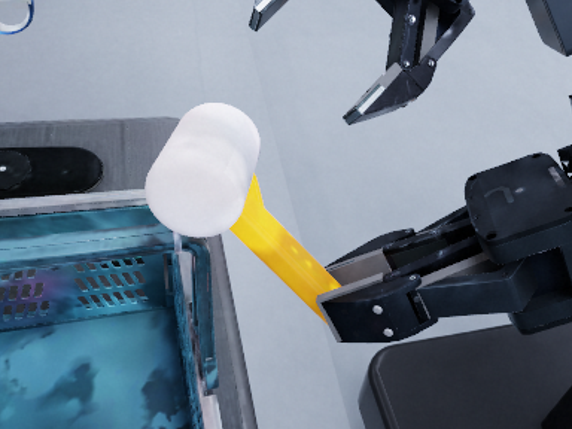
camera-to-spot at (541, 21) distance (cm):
26.0
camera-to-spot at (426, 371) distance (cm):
114.6
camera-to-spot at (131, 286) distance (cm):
56.4
